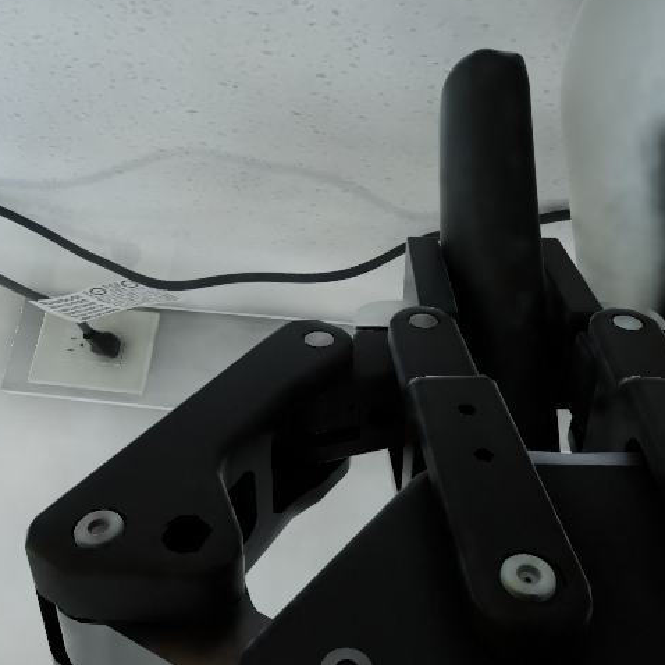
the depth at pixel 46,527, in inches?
3.3 in
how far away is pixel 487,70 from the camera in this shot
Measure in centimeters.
15.1 cm
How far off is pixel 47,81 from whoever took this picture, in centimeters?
37.5 cm
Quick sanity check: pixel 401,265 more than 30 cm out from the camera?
yes
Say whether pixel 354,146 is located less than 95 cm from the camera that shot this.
yes
